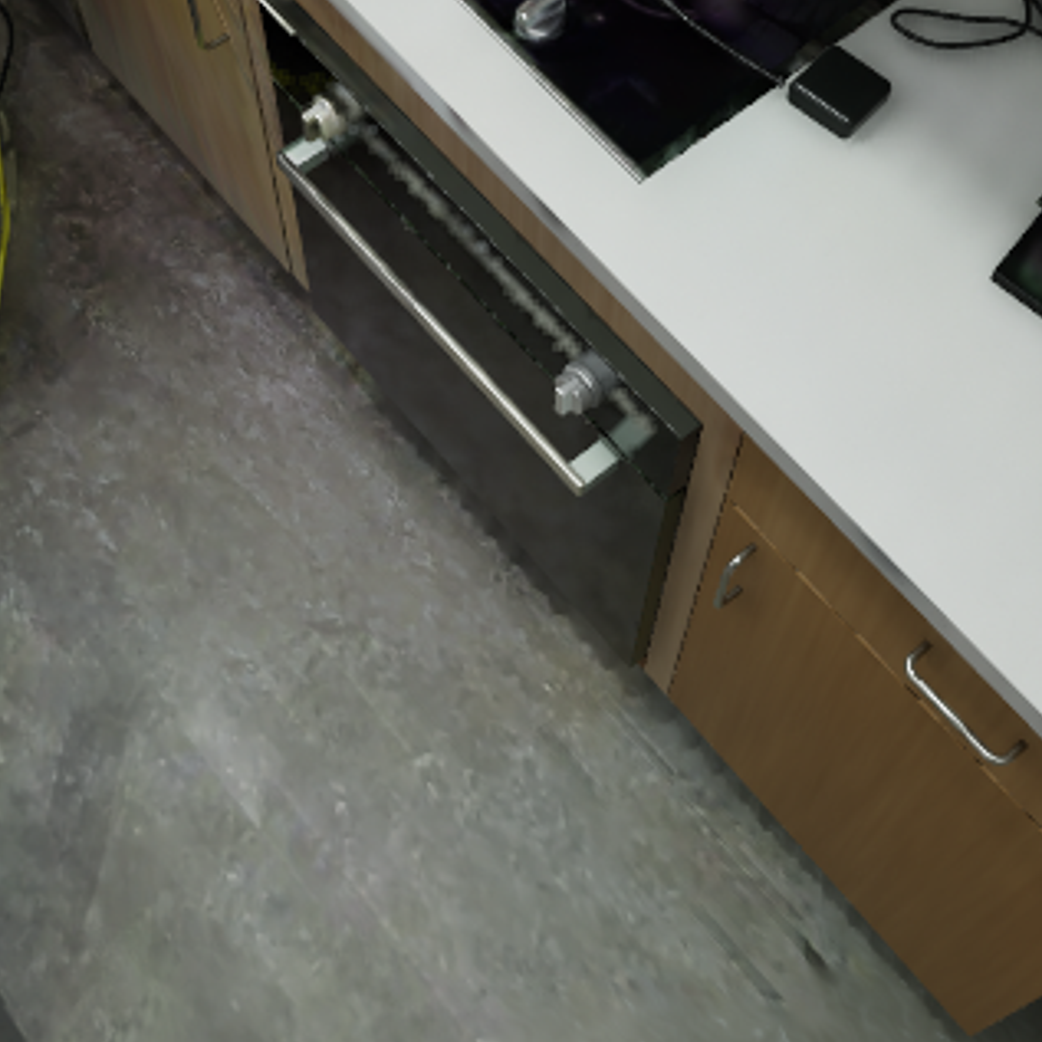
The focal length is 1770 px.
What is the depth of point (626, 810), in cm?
207.2
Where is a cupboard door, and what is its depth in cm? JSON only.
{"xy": [760, 626], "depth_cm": 164.6}
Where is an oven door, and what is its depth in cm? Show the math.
Location: (557, 465)
Endpoints: (278, 151), (661, 584)
Apparent size = √((661 - 278)² + (584 - 151)²) = 578 px
Real size ≈ 57.0 cm
Distance from the camera = focal length × real size / apparent size = 1770 × 57.0 / 578 = 174.6 cm
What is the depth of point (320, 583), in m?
2.183
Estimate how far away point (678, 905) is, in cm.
202.4
